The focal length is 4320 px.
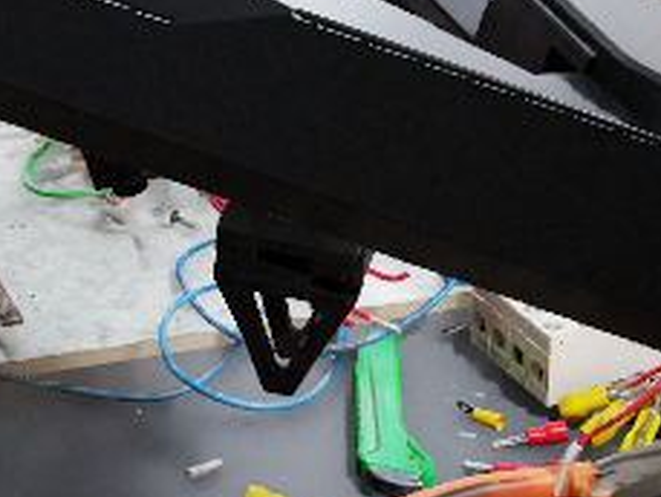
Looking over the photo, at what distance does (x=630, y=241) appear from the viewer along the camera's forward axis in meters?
1.646

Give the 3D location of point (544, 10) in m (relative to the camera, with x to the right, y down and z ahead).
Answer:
(0.085, -0.095, 1.725)

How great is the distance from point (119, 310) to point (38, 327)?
4.5 cm

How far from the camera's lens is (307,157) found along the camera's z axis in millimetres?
1640

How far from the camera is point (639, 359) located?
216.2 cm

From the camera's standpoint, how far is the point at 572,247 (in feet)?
5.404

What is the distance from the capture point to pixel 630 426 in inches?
84.52

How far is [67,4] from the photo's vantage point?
5.338 ft

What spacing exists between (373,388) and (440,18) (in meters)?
0.360

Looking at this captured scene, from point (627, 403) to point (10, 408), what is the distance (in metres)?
0.307

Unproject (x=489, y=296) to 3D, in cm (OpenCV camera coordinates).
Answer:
(8.0, 2.4, 217.2)

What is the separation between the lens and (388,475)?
2.079 meters

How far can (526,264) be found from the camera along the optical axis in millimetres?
1649

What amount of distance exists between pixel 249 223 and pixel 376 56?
32.8 cm
